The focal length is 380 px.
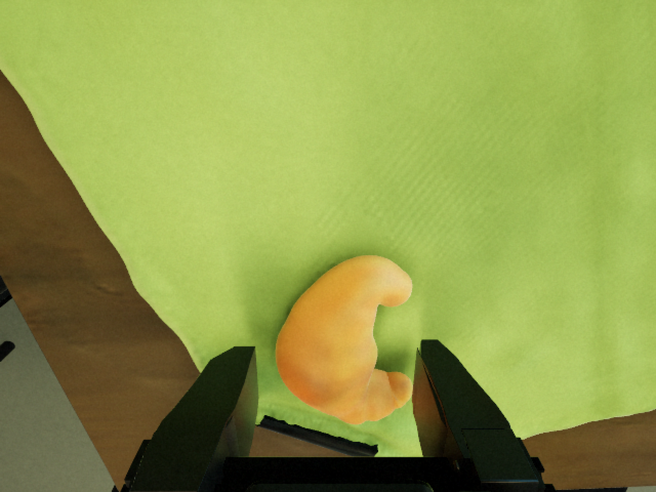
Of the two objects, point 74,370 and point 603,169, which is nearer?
point 603,169

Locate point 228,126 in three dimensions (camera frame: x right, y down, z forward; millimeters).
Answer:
(-28, -34, 107)

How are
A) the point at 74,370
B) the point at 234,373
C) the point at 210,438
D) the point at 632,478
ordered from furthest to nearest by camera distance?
the point at 632,478 → the point at 74,370 → the point at 234,373 → the point at 210,438

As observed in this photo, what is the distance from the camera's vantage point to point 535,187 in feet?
0.38

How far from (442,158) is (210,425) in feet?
0.31

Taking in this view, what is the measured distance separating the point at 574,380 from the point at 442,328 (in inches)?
2.51

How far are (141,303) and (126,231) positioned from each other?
30 millimetres

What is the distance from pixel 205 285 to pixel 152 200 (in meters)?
0.03

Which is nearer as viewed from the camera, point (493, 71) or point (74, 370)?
point (493, 71)

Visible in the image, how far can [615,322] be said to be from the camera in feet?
0.46

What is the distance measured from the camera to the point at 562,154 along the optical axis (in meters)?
0.11

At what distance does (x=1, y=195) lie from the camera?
0.12m

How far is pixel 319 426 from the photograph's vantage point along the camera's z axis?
0.518ft

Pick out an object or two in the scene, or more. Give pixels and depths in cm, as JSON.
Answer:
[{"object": "orange croissant", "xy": [309, 350], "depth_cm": 11.5}]

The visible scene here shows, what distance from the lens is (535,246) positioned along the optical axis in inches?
4.97

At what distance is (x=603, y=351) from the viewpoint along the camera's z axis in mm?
147

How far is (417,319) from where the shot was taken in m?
0.14

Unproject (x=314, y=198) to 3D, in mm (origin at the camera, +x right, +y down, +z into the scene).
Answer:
(-4, -15, 118)
